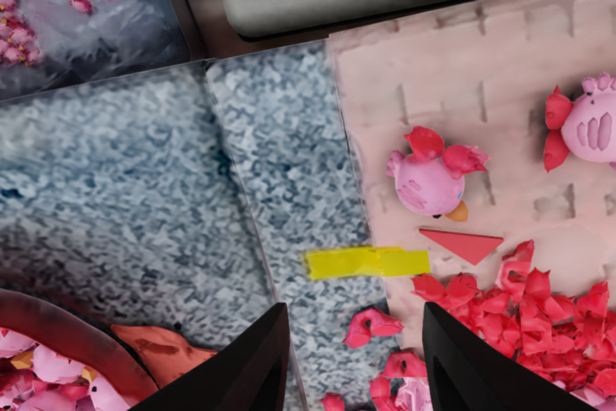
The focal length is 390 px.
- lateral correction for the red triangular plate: right
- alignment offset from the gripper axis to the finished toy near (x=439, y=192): 3.4 cm right, 1.9 cm up
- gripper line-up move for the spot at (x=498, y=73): 6.0 cm right, 6.1 cm up
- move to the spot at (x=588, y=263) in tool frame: 12.1 cm right, 3.1 cm down, 8.2 cm forward
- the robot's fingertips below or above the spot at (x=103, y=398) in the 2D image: above
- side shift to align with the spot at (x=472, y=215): 5.8 cm right
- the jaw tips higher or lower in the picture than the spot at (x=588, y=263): lower
